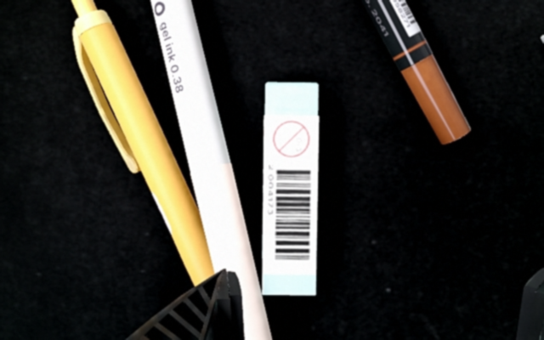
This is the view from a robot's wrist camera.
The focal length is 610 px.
What's the offset between my fingertips and point (60, 42), per axis of my own frame, in centimetres? A rough figure will do. Spell it out. -> seven centimetres left, three centimetres up and eight centimetres forward
Please report the distance between the fingertips and the yellow pen at (150, 156). I need it in centimetres. A rough figure will do. Spell it out. -> seven centimetres
How far left or right should I steer the arm to line up with point (35, 332), in centimetres? A rough figure will do. Spell it out. -> eight centimetres left
hmm, the marker at (397, 31)... left of my hand or right? -> right
From the jaws, how far left or right is the white pen at (189, 98), in centimetres? A rough figure will do. Spell it out. -> three centimetres left
